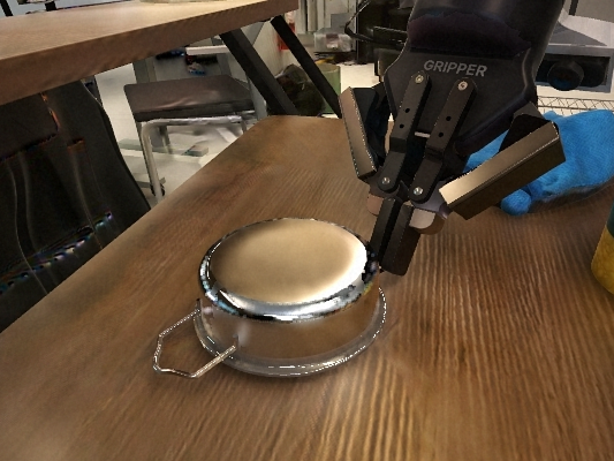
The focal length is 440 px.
(1) The silver pot at 313,278 is it farther from camera than the spot at pixel 226,173?
Solution: Nope
(2) The spot at pixel 241,382 vs the spot at pixel 383,111: is the first one nearer the camera?
Solution: Yep
(3) The spot at pixel 244,37 and the spot at pixel 168,239: which one is nearer to the camera?
Solution: The spot at pixel 168,239
(4) camera to the spot at pixel 454,317 distance pls
I need it in mm.
Solution: 219 millimeters
(5) Tell me the distance from the viewpoint to the spot at pixel 106,35. I need it in mm.
Solution: 202 millimeters
(6) how far apart the spot at pixel 244,37 and the silver pot at 313,278
I need it in mm.
Solution: 414 millimeters
